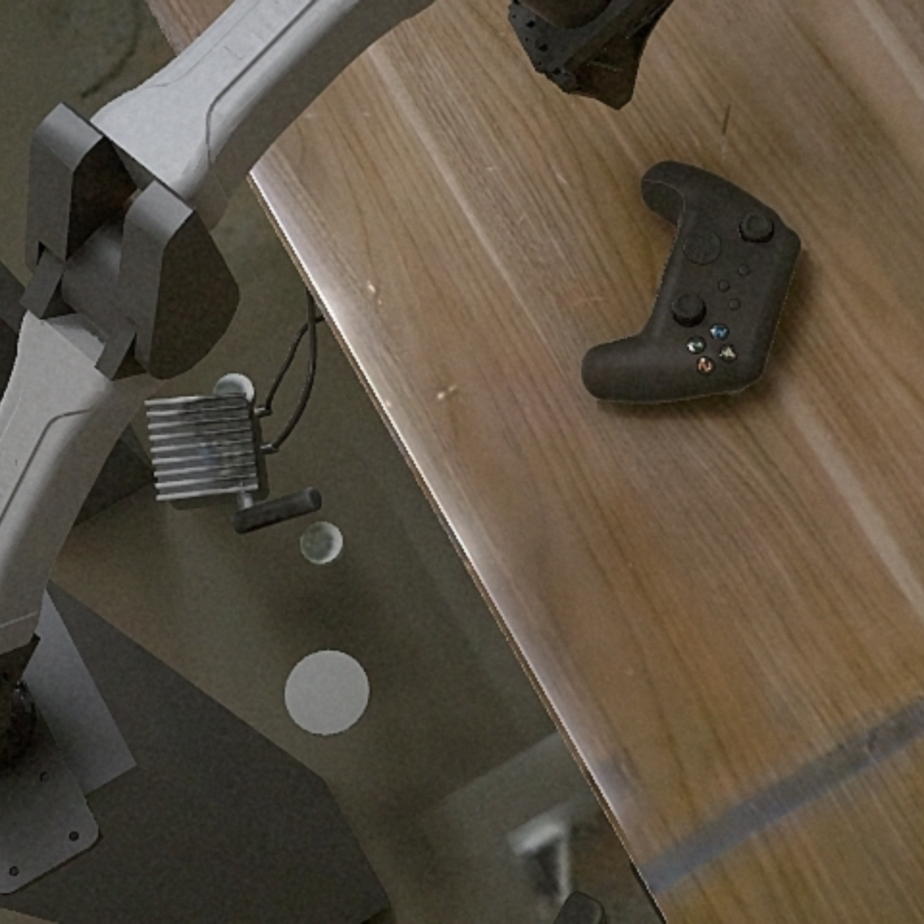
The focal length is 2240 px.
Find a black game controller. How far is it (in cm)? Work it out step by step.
Pixel: (747, 256)
Edge pixels: (660, 401), (733, 182)
Apparent span = sqrt((733 - 660)^2 + (401 - 182)^2) = 231 px
Physical span ≈ 14.1 cm
Distance from the camera = focal length * physical span / apparent span = 2240 * 14.1 / 231 = 136.7 cm
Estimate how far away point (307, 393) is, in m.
1.877
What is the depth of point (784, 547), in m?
1.319
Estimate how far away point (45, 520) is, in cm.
117.0
